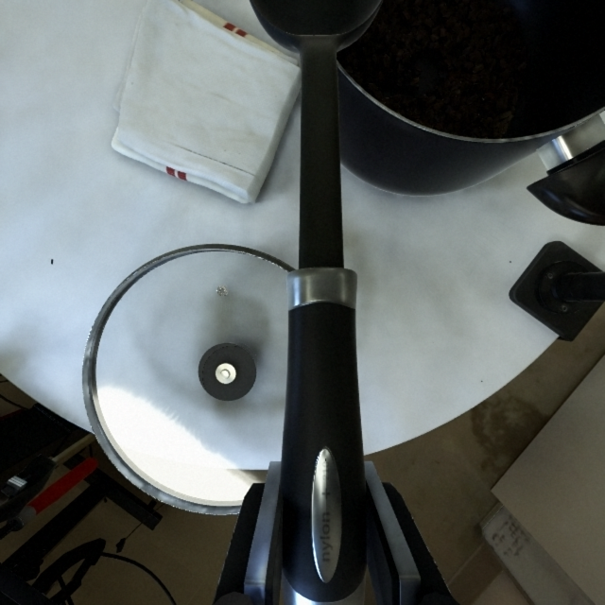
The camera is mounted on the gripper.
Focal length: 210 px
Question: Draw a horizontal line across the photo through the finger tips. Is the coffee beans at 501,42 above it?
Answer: yes

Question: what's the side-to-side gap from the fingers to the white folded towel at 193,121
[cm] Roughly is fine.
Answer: left 12 cm

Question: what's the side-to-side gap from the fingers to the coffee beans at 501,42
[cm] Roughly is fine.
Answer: right 19 cm

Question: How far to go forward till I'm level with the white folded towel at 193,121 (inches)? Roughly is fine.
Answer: 5 in

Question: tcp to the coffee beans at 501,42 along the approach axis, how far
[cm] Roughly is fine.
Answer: 14 cm

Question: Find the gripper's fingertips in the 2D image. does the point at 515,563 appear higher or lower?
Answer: lower

